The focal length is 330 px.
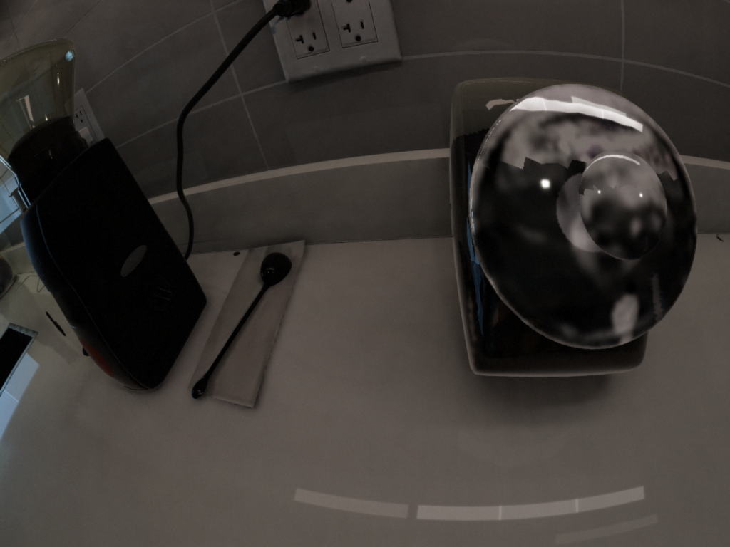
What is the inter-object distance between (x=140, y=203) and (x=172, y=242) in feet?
0.208

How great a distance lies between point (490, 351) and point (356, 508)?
0.460 ft

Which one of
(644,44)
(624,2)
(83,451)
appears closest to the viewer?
(624,2)

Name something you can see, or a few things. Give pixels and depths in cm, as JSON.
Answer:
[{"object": "jar lid", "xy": [583, 159], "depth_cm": 11.9}, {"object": "black coffee scoop", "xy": [275, 273], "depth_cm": 37.4}, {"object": "napkin", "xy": [254, 335], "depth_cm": 32.5}, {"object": "black coffee grinder", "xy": [104, 209], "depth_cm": 22.9}]

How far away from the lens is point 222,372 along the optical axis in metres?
0.296

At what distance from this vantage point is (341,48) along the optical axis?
10.32 inches

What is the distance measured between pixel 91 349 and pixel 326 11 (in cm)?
39.6

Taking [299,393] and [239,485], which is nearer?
[239,485]

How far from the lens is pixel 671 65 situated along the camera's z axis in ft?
0.615

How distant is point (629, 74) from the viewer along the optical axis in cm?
21.5

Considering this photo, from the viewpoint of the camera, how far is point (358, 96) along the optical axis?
0.985 feet

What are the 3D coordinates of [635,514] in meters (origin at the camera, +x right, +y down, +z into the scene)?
(0.183, 0.164, 0.128)

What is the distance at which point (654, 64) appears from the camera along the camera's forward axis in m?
0.196

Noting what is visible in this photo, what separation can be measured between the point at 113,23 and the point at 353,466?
54.4 cm

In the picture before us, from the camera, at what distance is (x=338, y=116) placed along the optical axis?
1.046 feet

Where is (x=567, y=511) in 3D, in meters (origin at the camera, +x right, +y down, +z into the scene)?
(0.134, 0.157, 0.150)

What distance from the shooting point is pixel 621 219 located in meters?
0.098

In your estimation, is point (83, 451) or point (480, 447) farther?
point (83, 451)
